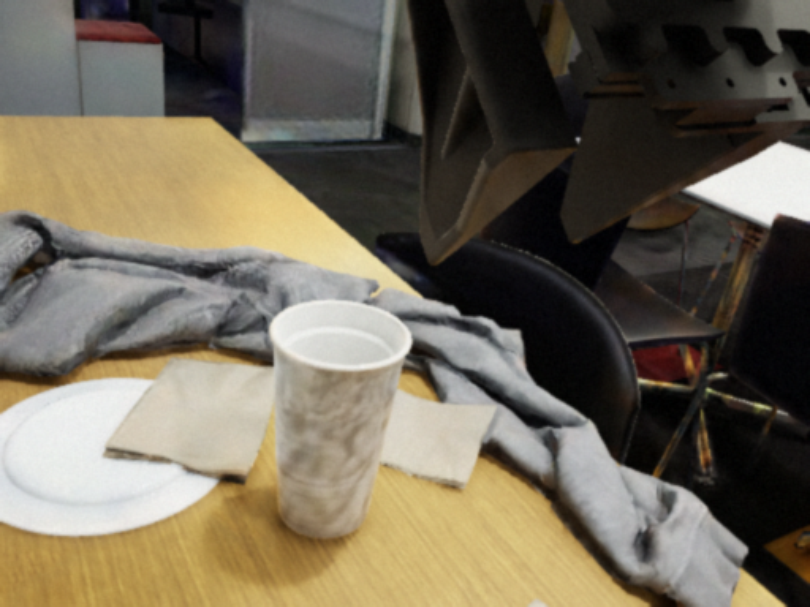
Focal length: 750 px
The true length of the cup at <318, 351>, not its pixel size, is 162 millimeters.
The cup at <318, 351> is roughly 73 millimeters across.
From where the picture was taken, the brown napkin at <233, 421> is about 610 millimeters away.
Between the white plate at <75, 419> and the gray cloth at <212, 294>, the lens is nearest to the white plate.
